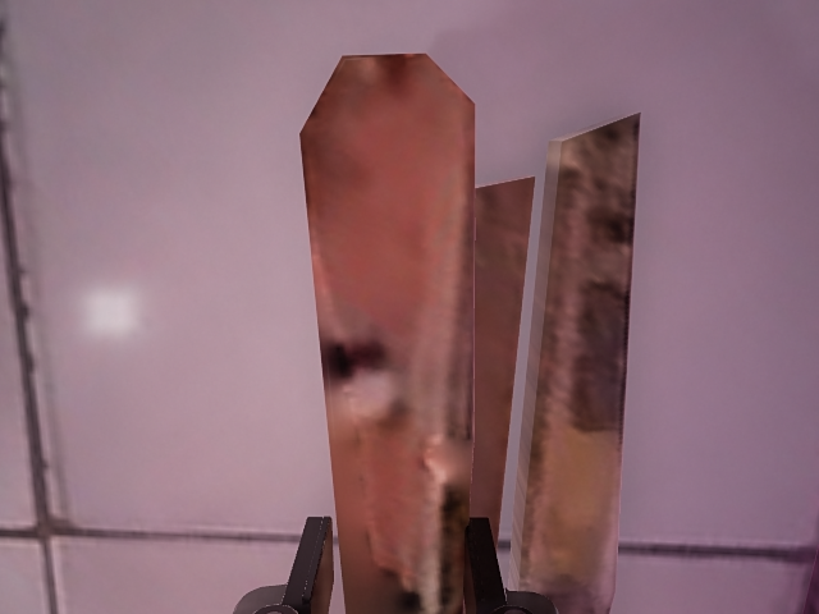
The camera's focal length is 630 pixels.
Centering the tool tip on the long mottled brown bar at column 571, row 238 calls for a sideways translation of 49 mm to the right.
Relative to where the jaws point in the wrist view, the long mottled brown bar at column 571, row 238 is 85 mm up.
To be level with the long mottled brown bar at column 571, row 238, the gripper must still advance 21 mm.
